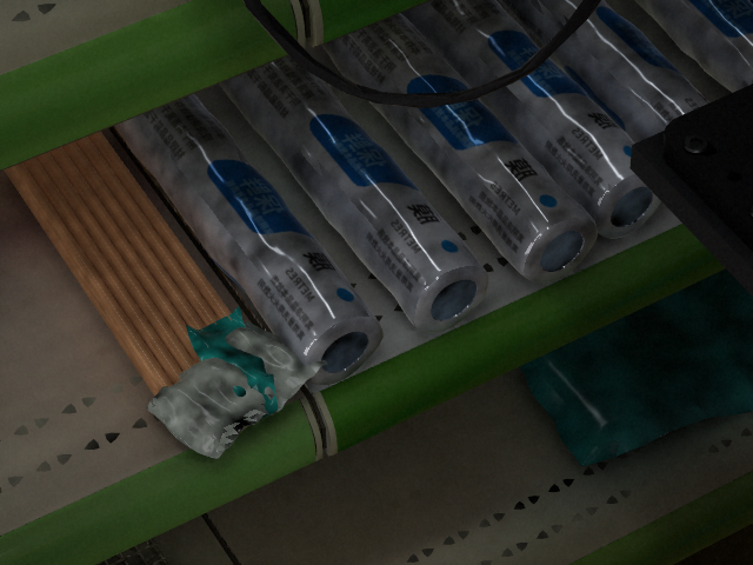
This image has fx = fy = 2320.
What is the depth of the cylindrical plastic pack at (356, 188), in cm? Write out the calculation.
Real span ~ 4.5 cm
Edge pixels: (323, 216), (392, 159)
Apparent span = sqrt((392 - 323)**2 + (216 - 159)**2) = 89 px
Depth = focal length * real span / apparent span = 2320 * 4.5 / 89 = 117.3 cm
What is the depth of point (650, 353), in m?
1.463
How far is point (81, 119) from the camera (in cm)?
88.9
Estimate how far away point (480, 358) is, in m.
1.149
